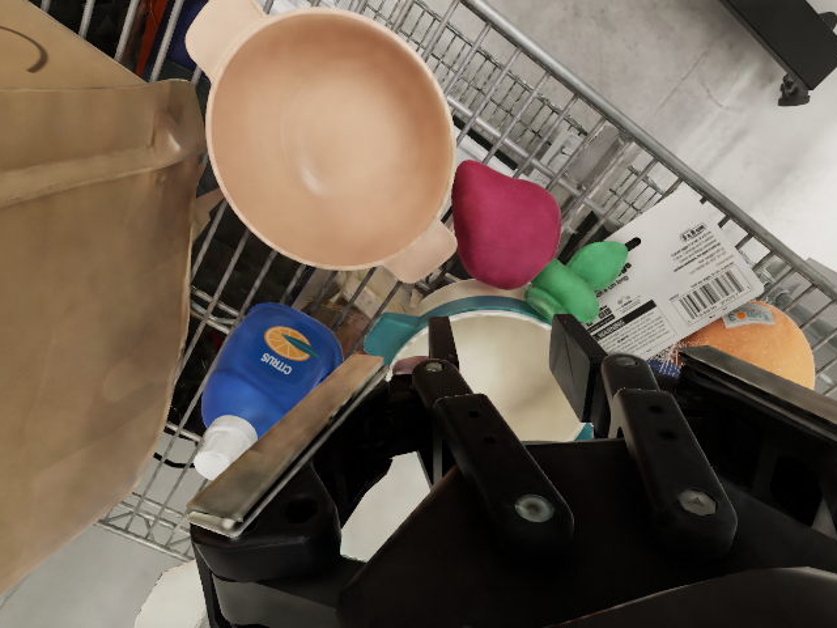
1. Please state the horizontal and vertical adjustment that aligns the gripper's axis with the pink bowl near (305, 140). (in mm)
left 92 / up 66
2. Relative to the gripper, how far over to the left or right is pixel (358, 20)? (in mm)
left 52
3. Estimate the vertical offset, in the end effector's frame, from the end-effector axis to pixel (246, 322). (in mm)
down 39
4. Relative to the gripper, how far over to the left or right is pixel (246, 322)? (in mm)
left 134
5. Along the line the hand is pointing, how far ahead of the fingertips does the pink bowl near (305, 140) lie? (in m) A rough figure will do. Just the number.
0.14
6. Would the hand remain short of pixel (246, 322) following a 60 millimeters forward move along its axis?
yes
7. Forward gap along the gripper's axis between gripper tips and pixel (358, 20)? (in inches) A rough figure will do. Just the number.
3
